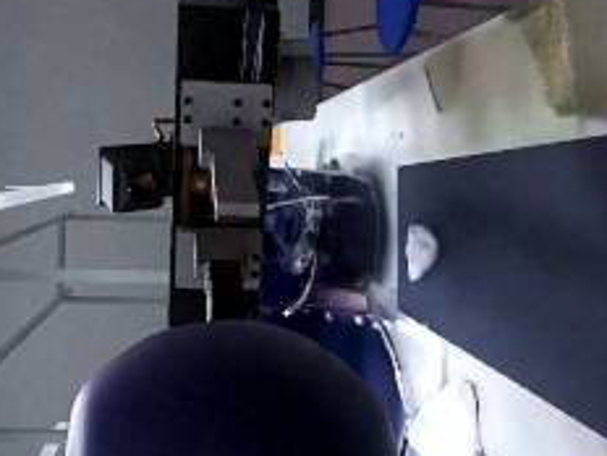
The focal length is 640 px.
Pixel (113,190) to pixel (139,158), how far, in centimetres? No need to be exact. 2 centimetres
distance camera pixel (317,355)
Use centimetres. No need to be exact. 16 centimetres
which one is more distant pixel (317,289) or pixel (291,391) pixel (317,289)
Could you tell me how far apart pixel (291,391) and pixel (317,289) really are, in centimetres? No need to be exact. 36 centimetres
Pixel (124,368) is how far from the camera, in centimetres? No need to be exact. 16 centimetres
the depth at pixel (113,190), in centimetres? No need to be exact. 26 centimetres
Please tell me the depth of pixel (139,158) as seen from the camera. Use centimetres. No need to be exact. 27 centimetres
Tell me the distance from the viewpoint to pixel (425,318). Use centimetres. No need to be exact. 40 centimetres
